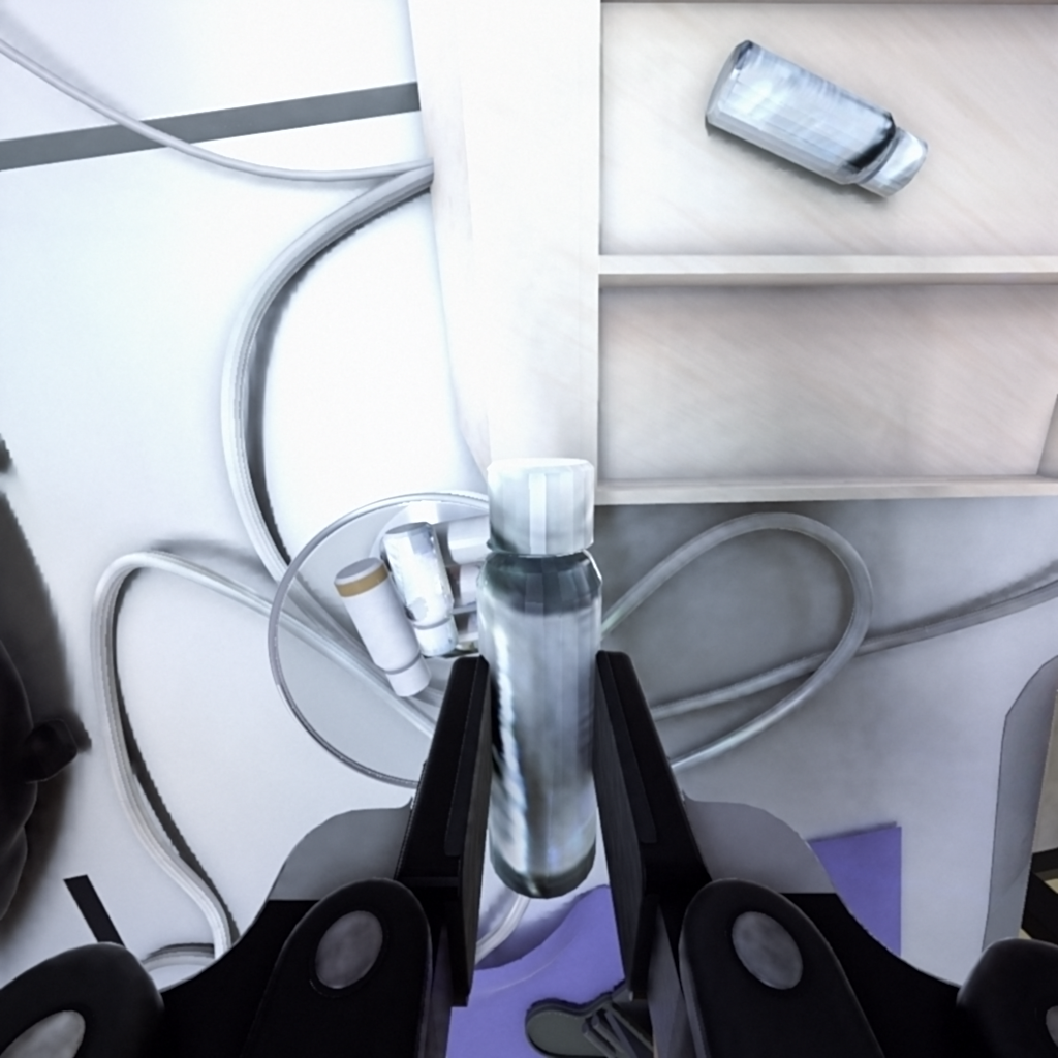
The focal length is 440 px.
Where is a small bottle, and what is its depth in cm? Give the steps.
Position in the image: (438, 636)
Endpoints: (405, 523), (440, 655)
Apparent size = sqrt((440 - 405)^2 + (655 - 523)^2) = 137 px
Actual size: about 5.9 cm
Distance from the camera = focal length * actual size / apparent size = 440 * 5.9 / 137 = 18.9 cm
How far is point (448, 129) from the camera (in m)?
0.16
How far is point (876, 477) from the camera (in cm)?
21.1
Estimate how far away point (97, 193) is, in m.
0.18
